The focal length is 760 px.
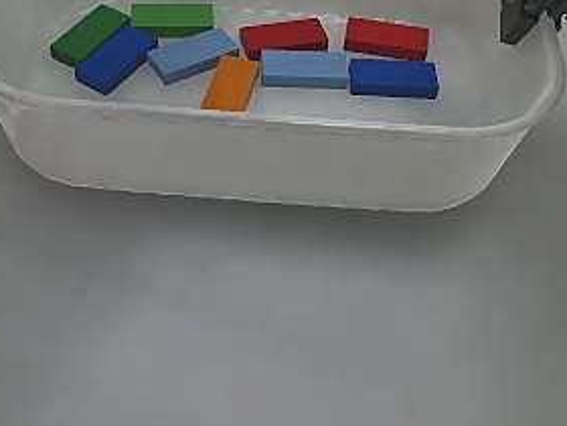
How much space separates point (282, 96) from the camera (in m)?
0.376

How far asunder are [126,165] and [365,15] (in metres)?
0.176

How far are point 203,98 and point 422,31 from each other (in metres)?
0.122

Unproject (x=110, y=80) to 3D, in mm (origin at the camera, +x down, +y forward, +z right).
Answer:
(-64, 361, -83)

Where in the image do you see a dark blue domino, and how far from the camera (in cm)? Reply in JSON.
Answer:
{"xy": [110, 57], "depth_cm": 37.1}

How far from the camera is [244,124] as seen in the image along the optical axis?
0.916 ft

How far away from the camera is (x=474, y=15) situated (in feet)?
1.305

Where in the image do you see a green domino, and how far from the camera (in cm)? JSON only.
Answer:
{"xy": [175, 19], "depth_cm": 39.4}

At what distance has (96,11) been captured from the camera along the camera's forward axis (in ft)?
1.289

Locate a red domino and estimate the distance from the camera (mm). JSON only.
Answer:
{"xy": [414, 37], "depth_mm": 401}

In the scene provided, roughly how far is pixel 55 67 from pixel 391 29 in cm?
17.3

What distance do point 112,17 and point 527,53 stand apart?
0.663ft

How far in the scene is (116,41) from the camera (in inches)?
14.93

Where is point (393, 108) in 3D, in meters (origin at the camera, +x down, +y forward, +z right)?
(-0.051, 0.378, 0.053)

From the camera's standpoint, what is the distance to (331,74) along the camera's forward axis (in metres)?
0.378

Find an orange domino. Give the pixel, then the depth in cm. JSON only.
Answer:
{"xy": [235, 90], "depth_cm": 36.4}

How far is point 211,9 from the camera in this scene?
0.402 metres

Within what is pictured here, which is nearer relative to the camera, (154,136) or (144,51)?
(154,136)

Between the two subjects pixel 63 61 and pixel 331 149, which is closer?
pixel 331 149

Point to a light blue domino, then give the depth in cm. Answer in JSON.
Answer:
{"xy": [193, 53], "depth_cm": 37.8}

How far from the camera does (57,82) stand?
0.368 metres

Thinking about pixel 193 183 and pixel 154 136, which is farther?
pixel 193 183
